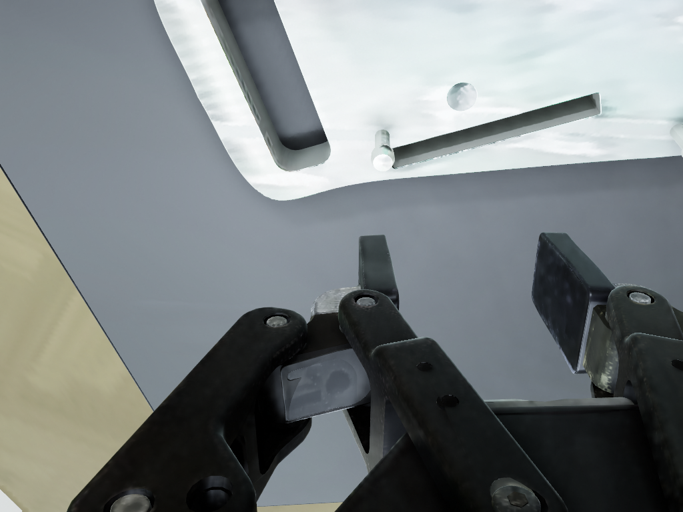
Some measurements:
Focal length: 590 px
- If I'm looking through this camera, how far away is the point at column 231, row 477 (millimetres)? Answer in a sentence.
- The point at column 231, row 477 appears at a camera distance of 80 millimetres.
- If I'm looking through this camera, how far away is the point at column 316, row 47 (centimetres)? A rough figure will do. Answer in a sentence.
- From the lens, the point at column 316, row 47 is about 25 centimetres away.
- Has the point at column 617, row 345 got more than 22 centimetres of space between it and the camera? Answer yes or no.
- no
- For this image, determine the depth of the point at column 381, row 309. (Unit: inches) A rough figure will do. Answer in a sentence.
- The point at column 381, row 309 is at a depth of 5 inches.
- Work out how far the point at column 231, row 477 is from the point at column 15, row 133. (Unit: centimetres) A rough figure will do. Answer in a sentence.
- The 3D distance between the point at column 231, row 477 and the point at column 15, row 133 comes to 29 centimetres.
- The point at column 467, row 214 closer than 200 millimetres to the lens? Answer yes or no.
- no
